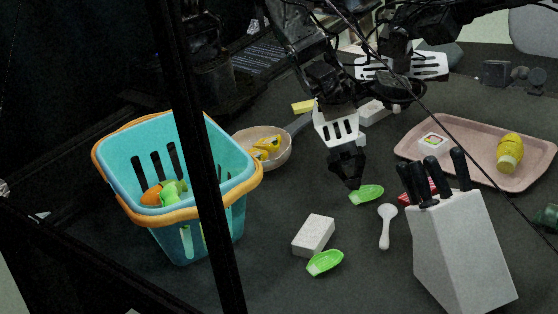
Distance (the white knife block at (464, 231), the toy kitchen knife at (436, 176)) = 71 mm
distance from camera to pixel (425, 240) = 776 mm
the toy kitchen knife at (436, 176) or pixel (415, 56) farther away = pixel (415, 56)
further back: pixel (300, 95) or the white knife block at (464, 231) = pixel (300, 95)
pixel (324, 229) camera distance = 909 mm
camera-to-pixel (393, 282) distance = 840 mm
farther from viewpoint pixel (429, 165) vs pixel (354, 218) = pixel (354, 218)
